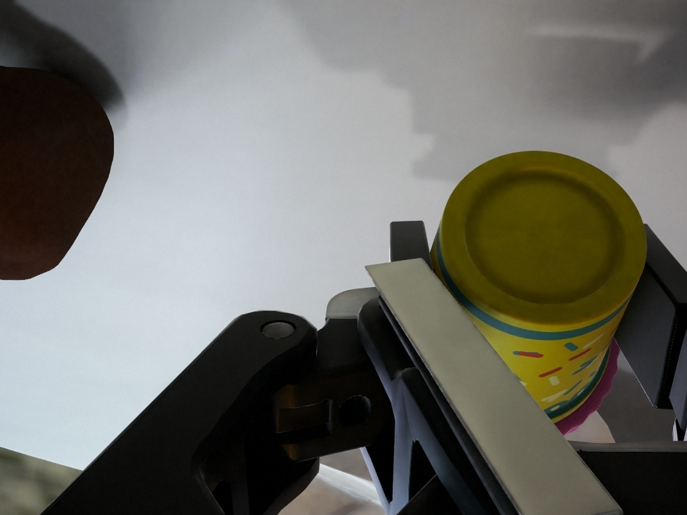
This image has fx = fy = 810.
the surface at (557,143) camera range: 203 millimeters.
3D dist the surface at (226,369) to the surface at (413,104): 102 millimeters.
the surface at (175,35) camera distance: 180 millimeters.
